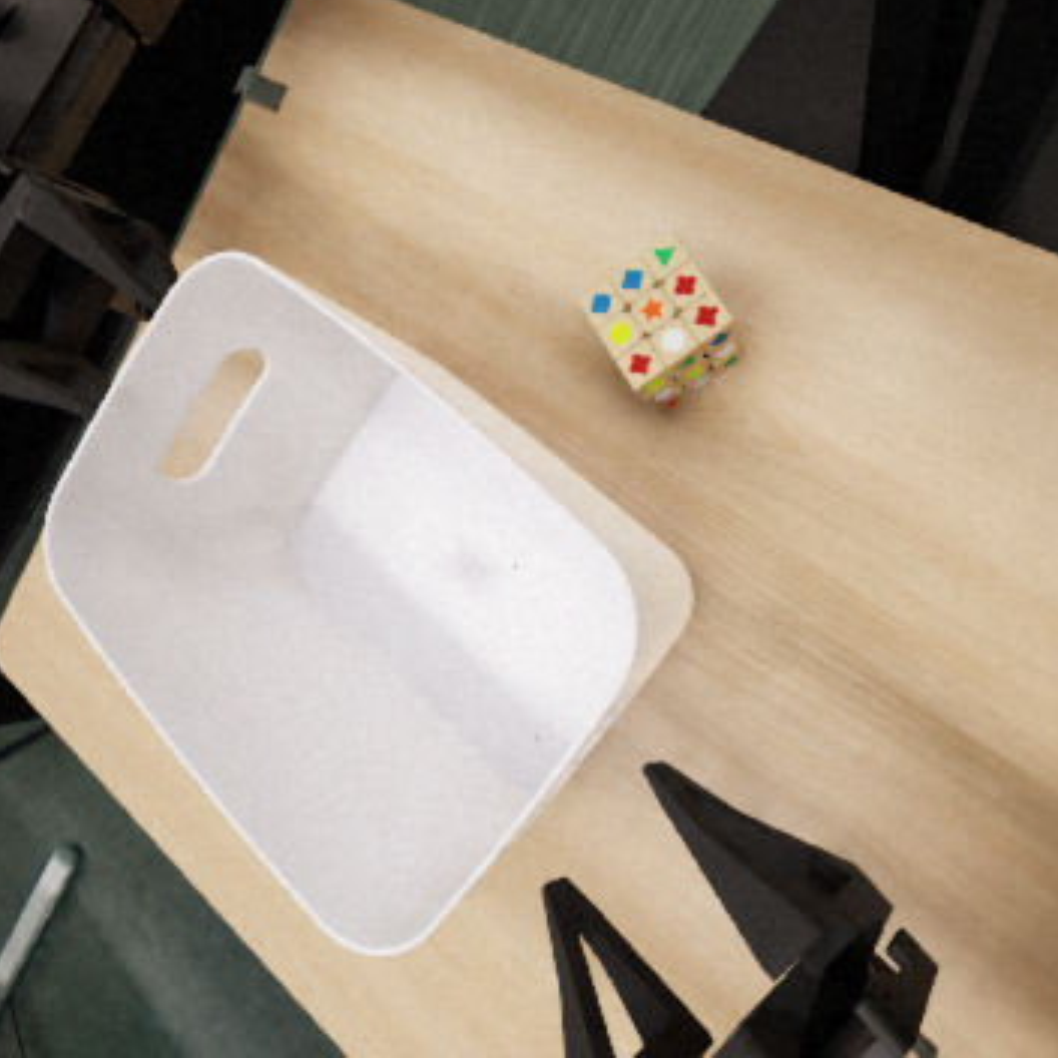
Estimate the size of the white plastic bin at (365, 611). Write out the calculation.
Actual size ~ 29.7 cm
Opposite edges: (95, 417), (558, 788)
Size in pixels = sqrt((558 - 95)**2 + (788 - 417)**2) = 593 px
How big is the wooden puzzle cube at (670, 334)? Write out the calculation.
Actual size ~ 7.4 cm
Opposite edges: (623, 267), (704, 384)
Size in pixels = sqrt((704 - 623)**2 + (384 - 267)**2) = 142 px
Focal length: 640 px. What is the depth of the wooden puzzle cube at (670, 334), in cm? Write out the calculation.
Distance from the camera = focal length * actual size / size in pixels = 640 * 7.4 / 142 = 33.4 cm
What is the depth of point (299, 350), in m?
0.343
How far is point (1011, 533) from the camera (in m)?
0.304
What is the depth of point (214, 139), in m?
1.319
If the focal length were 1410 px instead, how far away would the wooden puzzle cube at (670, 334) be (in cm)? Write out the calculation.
Distance from the camera = focal length * actual size / size in pixels = 1410 * 7.4 / 142 = 73.5 cm
